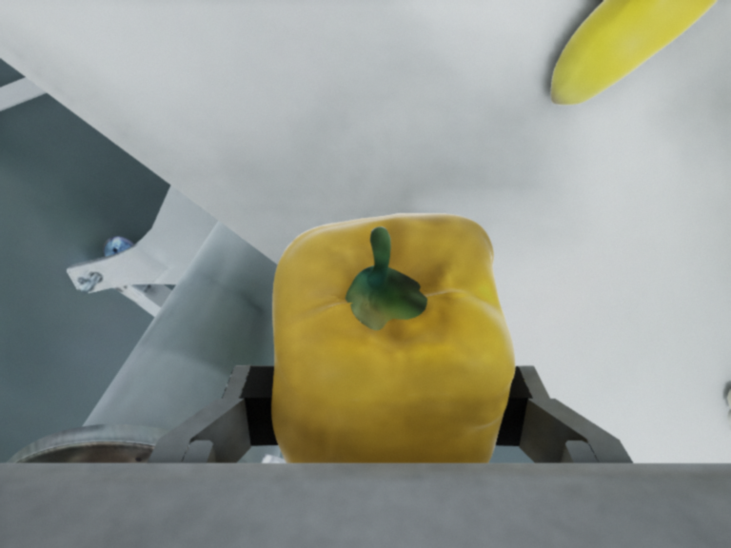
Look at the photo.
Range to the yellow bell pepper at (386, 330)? 4.9in
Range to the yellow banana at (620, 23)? 7.7in
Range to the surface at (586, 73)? 8.2in
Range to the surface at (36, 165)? 39.8in
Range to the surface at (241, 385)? 5.6in
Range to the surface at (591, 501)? 3.8in
